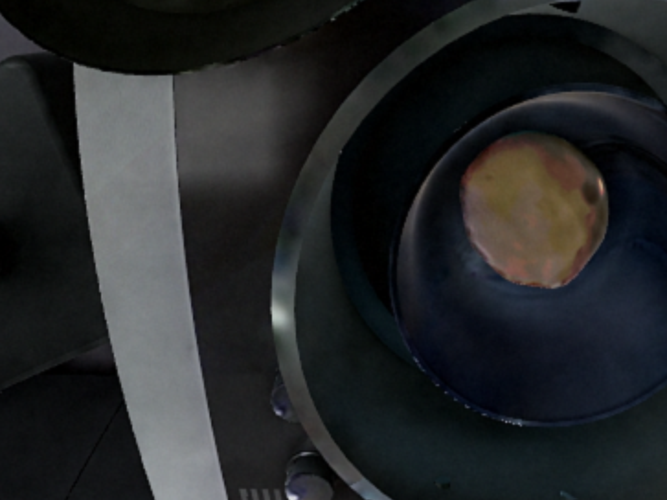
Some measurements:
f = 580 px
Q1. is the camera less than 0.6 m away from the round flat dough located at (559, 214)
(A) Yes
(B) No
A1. (A) Yes

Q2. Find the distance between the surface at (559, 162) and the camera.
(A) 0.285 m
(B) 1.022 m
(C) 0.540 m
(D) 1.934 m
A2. (A) 0.285 m

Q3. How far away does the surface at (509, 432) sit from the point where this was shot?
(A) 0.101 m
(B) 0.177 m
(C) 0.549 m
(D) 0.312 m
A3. (D) 0.312 m

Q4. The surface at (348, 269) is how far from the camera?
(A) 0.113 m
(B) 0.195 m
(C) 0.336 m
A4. (C) 0.336 m

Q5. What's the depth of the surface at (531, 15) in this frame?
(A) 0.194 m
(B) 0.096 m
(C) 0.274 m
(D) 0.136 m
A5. (C) 0.274 m

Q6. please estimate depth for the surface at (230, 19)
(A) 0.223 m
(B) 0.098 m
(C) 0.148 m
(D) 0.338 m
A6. (D) 0.338 m

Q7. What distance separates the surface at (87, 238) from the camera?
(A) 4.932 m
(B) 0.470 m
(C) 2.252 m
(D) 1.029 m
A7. (D) 1.029 m

